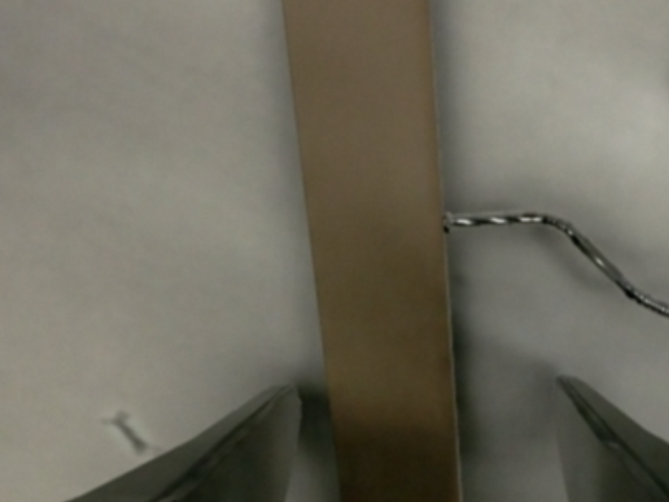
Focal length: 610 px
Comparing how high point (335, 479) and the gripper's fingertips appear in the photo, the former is lower.
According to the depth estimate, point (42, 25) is 5 inches from the camera.
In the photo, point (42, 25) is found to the left of the gripper.
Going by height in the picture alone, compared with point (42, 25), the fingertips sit lower.
